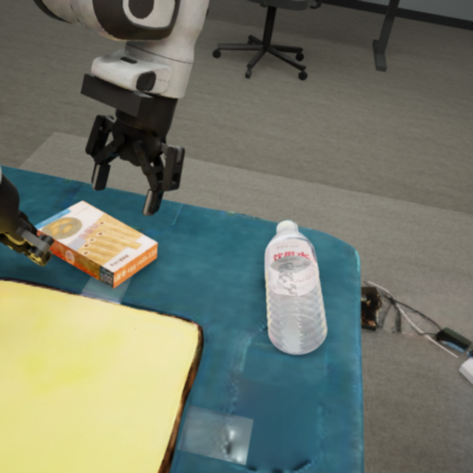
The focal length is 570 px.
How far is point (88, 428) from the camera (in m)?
0.579
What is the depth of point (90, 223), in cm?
81.6
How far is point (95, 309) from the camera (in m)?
0.716
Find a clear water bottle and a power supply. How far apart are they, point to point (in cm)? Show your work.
Clear water bottle: pixel (296, 331), depth: about 66.8 cm
Power supply: pixel (453, 340), depth: about 181.9 cm
Gap across the image: about 65.5 cm
Depth gap = 181.9 - 66.8 = 115.1 cm
Distance = sqrt(gap across the image^2 + depth gap^2) = sqrt(65.5^2 + 115.1^2) = 132.4 cm
